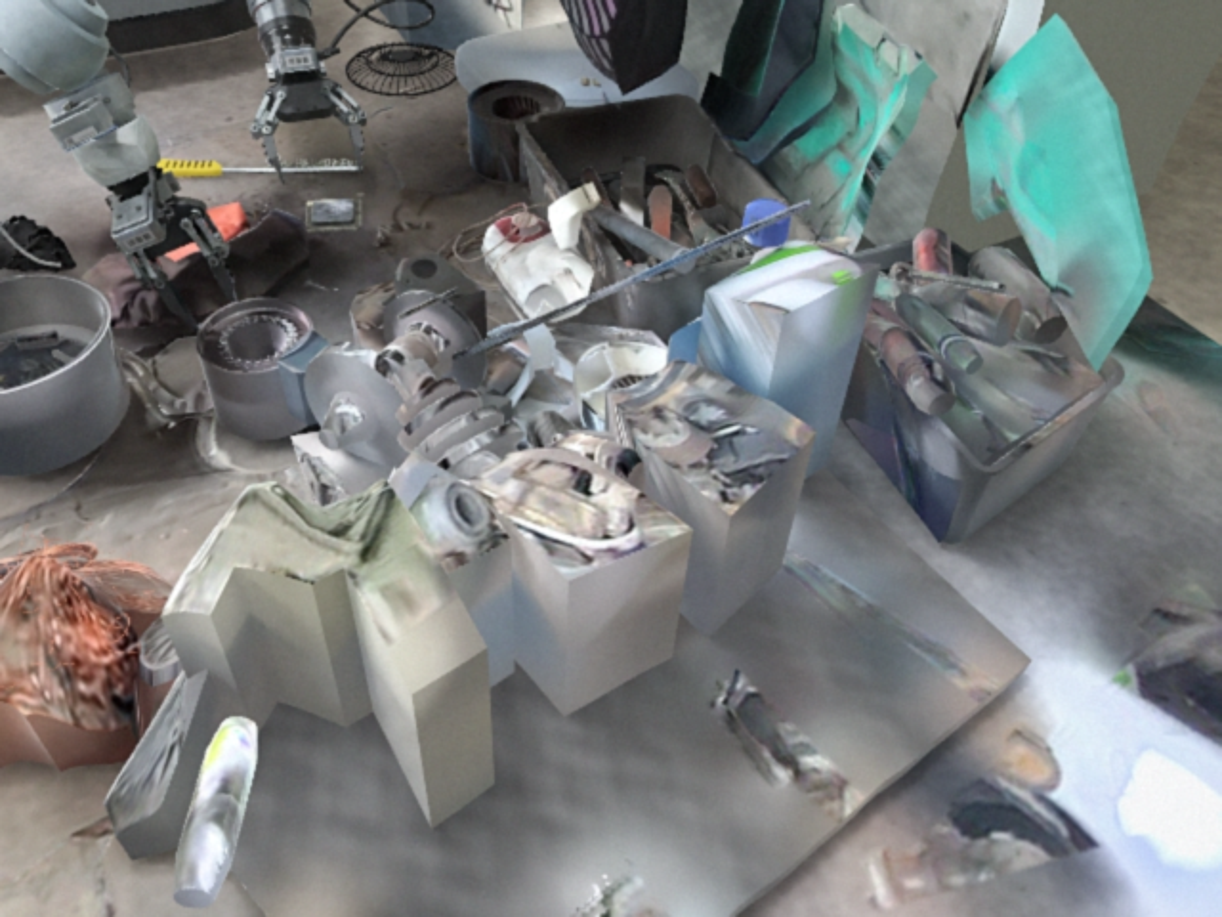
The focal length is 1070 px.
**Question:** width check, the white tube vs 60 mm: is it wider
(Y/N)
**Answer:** N.

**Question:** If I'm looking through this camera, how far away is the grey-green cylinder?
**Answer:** About 912 mm.

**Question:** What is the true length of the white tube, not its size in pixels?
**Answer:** About 113 mm.

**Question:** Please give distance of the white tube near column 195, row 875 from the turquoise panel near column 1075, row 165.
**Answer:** About 888 mm.

